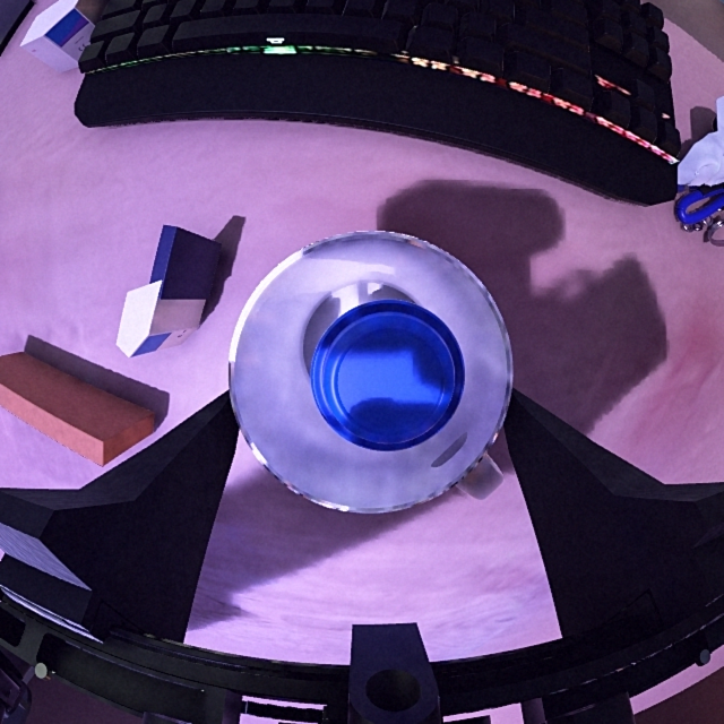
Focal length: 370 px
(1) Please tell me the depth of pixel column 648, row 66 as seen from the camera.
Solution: approx. 11.4 cm
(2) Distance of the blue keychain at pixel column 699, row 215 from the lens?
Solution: approx. 14.6 cm
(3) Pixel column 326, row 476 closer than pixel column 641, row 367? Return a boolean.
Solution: true
